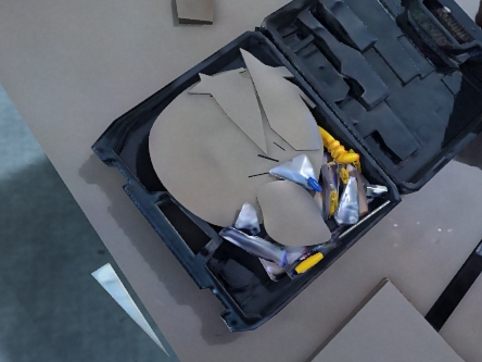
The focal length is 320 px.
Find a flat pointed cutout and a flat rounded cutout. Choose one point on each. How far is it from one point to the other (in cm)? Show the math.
Flat pointed cutout: pixel (294, 119), depth ≈ 47.1 cm
Flat rounded cutout: pixel (289, 220), depth ≈ 44.1 cm
Offset in the image plane ≈ 14.5 cm
Depth offset = 47.1 − 44.1 = 3.0 cm
Distance = √(offset in the image plane² + depth offset²) = √(14.5² + 3.0²) = 14.8 cm
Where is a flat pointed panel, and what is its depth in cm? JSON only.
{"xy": [237, 97], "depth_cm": 46.7}
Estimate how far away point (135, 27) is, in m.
0.526
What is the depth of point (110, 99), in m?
0.499
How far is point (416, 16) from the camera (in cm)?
55.0
